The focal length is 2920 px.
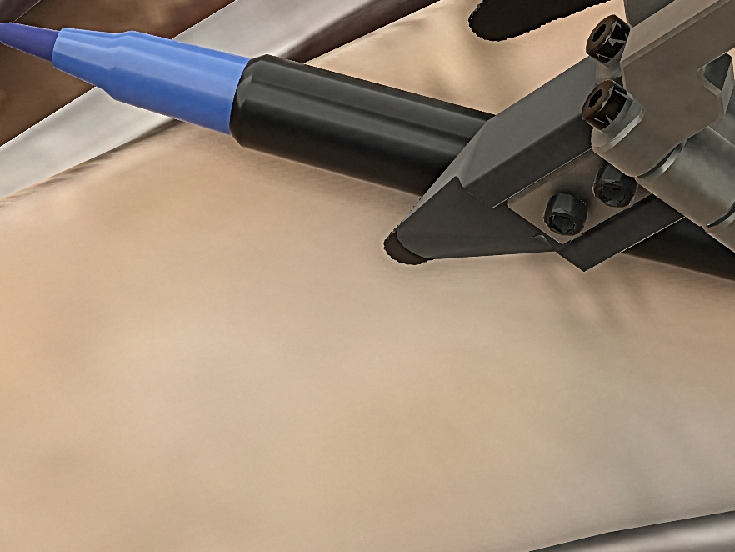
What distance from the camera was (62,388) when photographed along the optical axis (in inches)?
16.00

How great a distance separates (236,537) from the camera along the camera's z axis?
15.46 inches

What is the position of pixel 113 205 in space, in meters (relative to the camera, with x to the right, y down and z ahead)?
(-0.037, -0.010, 0.423)

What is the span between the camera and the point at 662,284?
414 mm

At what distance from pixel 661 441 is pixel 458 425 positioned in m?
0.03

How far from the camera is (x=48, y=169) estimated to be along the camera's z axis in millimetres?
584

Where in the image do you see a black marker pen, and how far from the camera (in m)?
(414, 146), 0.409 m

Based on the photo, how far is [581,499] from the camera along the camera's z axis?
1.295 ft

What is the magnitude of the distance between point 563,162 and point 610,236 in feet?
0.05

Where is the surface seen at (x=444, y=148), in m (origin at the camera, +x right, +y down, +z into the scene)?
(0.011, -0.018, 0.408)

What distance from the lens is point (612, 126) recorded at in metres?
0.33

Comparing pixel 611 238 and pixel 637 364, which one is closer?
pixel 611 238

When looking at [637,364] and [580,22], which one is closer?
[637,364]

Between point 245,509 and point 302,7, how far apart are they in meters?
0.23

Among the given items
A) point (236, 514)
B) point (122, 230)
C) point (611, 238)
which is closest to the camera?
point (611, 238)

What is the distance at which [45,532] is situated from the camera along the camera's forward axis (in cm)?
39.4

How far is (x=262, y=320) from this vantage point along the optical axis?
412 mm

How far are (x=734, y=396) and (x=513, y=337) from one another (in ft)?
0.10
